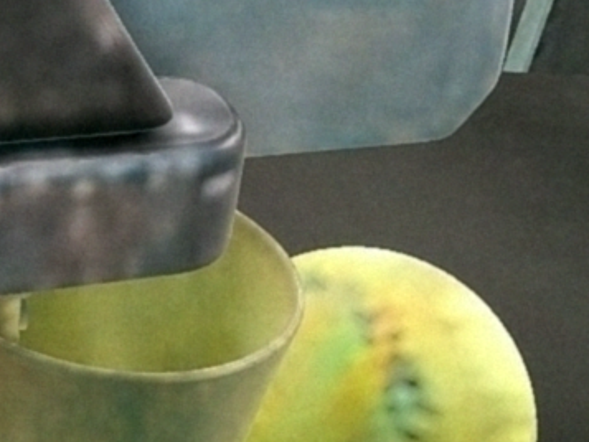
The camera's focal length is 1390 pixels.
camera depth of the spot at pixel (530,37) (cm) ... 167.9
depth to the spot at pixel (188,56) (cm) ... 21.7
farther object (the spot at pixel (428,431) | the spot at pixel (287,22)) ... spot at pixel (428,431)
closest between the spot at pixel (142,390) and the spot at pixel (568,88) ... spot at pixel (142,390)
